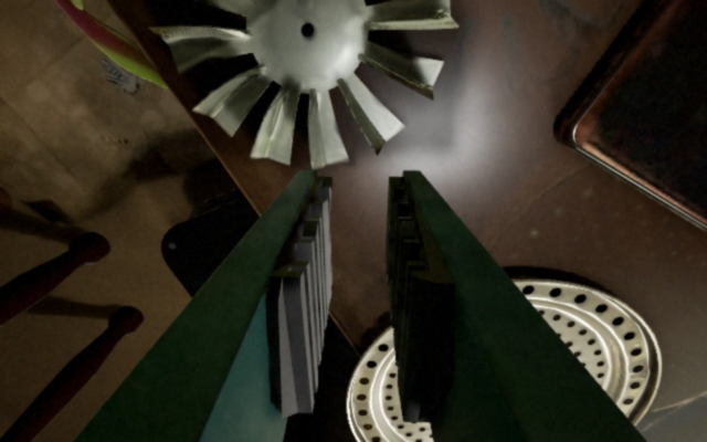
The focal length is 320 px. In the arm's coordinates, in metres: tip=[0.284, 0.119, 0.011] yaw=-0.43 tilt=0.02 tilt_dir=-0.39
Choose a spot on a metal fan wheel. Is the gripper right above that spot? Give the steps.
Metal fan wheel: at (314, 65)
Where the gripper would land: (357, 159)
Gap right in the picture: about -0.015 m
Gap up in the picture: about 0.036 m
Picture right, in the arm's axes = (cos(yaw), sin(yaw)) = (cos(-0.43), sin(-0.43)) = (0.909, -0.417)
Picture up, in the arm's axes = (-sin(yaw), cos(yaw)) = (0.417, 0.909)
Move = gap right * picture right + gap up * picture up = -0.015 * (0.909, -0.417) + 0.036 * (0.417, 0.909) = (0.001, 0.039) m
Goal = tip + move = (0.284, 0.119) + (0.001, 0.039) = (0.285, 0.158) m
Distance to move = sqrt(0.001^2 + 0.039^2) = 0.039 m
Lined up (within 0.02 m)? 0.039 >= 0.02, so no
